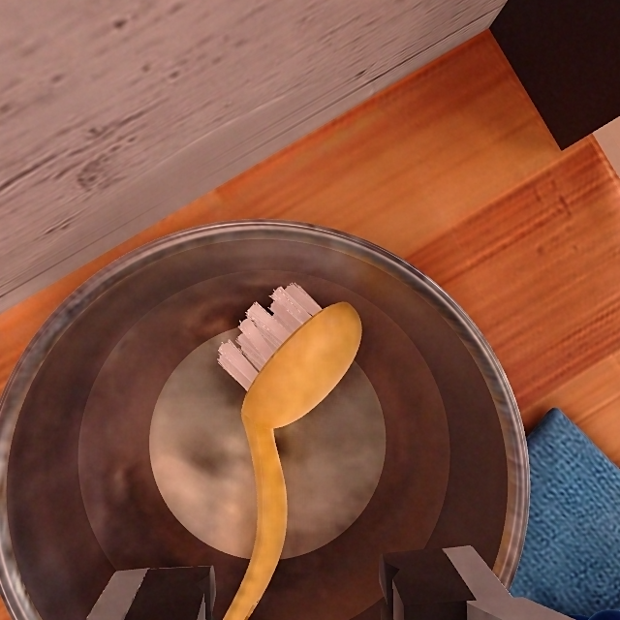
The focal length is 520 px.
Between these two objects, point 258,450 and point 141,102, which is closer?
point 141,102

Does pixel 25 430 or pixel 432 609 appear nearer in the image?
pixel 432 609

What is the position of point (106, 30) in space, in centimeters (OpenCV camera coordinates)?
(-2.7, -3.7, 7.0)

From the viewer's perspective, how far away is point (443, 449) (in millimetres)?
148

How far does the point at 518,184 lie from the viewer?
0.164 meters

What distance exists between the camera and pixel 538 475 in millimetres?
155

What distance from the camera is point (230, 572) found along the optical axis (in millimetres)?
157

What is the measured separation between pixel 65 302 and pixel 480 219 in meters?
0.120

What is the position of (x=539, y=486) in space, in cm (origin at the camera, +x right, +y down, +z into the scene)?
(6.8, 5.2, 15.5)

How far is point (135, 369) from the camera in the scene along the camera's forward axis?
154 millimetres

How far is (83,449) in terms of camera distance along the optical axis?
143 mm

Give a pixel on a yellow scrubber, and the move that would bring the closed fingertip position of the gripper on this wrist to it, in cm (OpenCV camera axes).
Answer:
[290,339], offset (-0.3, -4.0, 3.4)

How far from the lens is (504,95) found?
0.164 meters

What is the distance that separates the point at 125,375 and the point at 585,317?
0.141 metres

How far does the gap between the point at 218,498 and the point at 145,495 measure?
0.071ft

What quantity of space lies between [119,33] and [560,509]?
0.162 metres

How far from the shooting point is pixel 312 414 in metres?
0.159

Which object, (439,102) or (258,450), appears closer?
(258,450)
